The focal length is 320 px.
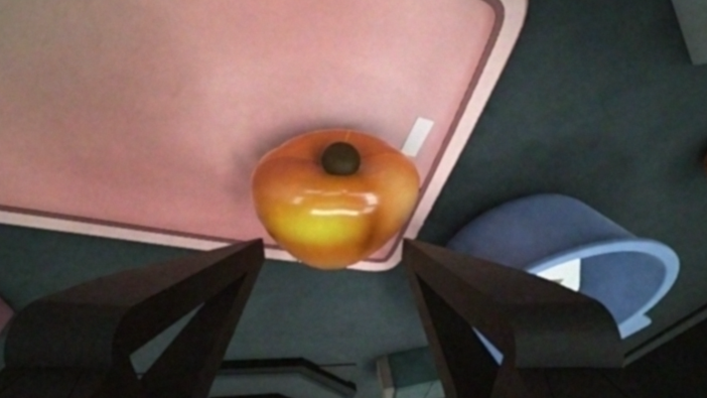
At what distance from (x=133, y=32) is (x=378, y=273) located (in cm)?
16.5

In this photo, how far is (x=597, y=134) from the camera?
0.155 m

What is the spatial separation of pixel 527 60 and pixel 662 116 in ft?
0.281

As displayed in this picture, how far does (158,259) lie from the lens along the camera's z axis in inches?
6.45

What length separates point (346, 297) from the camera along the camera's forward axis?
21.3cm

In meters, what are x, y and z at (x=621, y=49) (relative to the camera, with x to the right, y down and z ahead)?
(0.107, -0.060, 0.129)

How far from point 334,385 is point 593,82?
289 mm

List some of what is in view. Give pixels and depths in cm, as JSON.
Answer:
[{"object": "orange yellow pepper", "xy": [368, 184], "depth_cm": 9.2}]

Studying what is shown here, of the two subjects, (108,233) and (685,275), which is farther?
(685,275)

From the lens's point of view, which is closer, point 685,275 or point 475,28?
point 475,28

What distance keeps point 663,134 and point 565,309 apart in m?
0.164

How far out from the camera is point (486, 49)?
0.111 meters

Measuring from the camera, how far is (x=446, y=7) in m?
0.100

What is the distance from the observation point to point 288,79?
10.7 cm

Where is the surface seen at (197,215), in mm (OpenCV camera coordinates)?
(-68, 7, 138)

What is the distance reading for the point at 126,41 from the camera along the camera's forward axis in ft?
0.304

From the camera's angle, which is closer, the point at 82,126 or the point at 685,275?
the point at 82,126

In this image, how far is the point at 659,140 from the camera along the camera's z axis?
164mm
